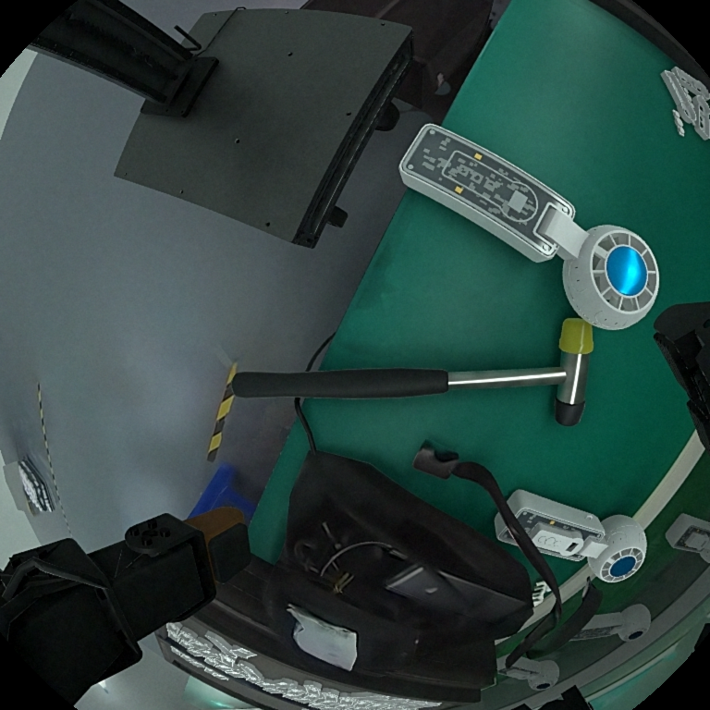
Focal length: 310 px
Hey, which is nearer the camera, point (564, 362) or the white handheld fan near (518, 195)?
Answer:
The white handheld fan near (518, 195).
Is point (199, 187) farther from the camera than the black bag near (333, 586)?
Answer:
Yes.
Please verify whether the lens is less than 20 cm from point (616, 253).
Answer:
Yes.
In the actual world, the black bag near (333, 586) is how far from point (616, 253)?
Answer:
28.9 cm.
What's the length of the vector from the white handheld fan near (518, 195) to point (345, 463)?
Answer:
21.0 cm.
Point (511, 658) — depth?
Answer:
17.6 cm.
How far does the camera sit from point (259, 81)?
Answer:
44.3 cm.
